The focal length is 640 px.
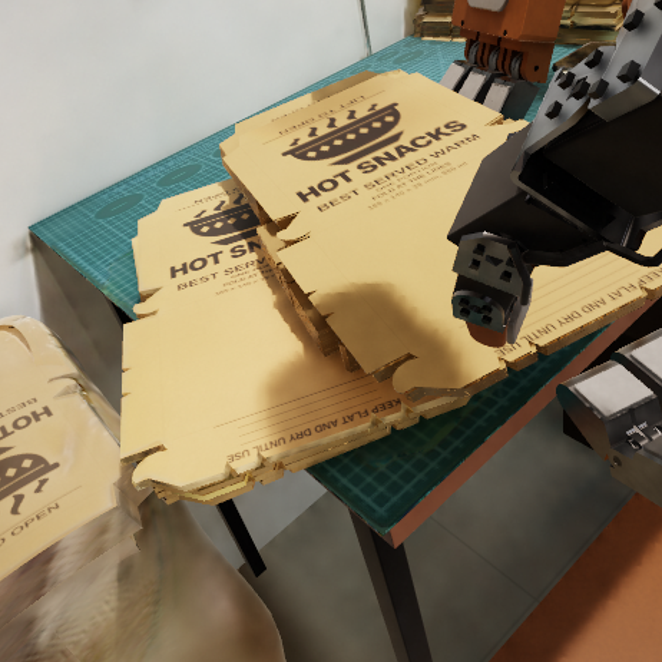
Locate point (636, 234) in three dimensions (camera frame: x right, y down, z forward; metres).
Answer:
(0.078, -0.025, 0.165)

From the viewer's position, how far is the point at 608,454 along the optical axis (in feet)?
0.924

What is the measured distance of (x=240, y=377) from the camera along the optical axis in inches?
16.27

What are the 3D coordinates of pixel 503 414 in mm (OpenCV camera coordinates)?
(100, 49, 375)

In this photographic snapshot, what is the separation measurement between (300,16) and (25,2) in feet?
1.191

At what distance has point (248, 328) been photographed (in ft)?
1.482

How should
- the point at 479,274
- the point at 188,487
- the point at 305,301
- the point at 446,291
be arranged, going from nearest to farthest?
the point at 479,274
the point at 188,487
the point at 446,291
the point at 305,301

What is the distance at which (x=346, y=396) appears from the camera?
1.247ft

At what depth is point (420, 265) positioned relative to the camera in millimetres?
400

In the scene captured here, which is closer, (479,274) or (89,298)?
(479,274)

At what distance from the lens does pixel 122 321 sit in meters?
0.814

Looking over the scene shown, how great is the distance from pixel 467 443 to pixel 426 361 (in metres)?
0.059

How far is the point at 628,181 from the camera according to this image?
0.491 ft

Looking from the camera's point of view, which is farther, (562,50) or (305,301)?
(562,50)

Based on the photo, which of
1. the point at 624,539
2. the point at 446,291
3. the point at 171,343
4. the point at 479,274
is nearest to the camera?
the point at 479,274

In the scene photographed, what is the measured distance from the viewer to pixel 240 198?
0.618 metres

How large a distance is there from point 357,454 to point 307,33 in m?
0.708

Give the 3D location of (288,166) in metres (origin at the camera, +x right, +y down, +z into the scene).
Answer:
(-0.036, -0.139, 0.535)

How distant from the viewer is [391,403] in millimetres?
368

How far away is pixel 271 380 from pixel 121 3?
1.786ft

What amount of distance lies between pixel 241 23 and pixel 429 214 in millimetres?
526

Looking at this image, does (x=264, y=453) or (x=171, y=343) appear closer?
(x=264, y=453)

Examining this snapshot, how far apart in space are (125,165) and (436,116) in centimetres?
42.7
